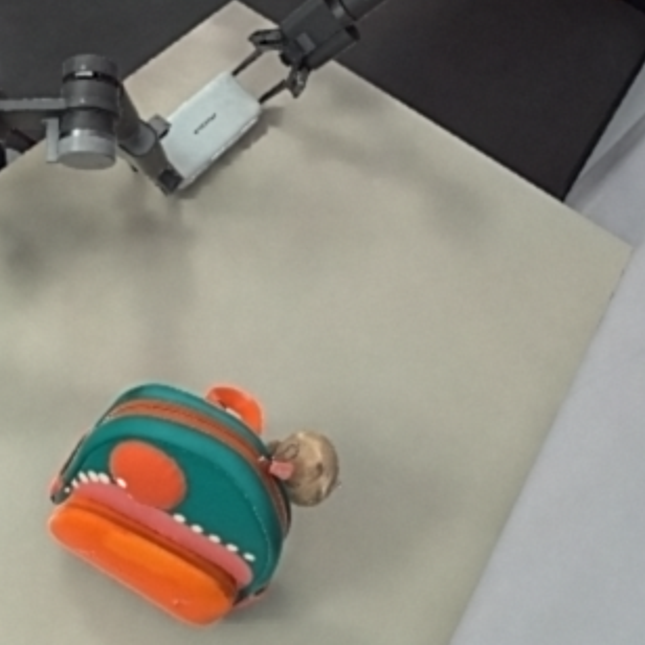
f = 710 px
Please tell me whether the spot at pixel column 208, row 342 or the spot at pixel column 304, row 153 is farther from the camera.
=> the spot at pixel column 304, row 153
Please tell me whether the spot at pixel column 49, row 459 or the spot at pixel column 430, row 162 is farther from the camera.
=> the spot at pixel column 430, row 162
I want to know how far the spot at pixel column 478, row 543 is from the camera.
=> 0.930 metres
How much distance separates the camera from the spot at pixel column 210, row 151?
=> 1.014 metres
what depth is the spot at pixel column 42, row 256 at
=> 0.904 metres
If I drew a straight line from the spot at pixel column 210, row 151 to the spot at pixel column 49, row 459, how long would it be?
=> 0.478 metres
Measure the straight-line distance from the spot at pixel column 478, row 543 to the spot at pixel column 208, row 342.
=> 0.407 metres
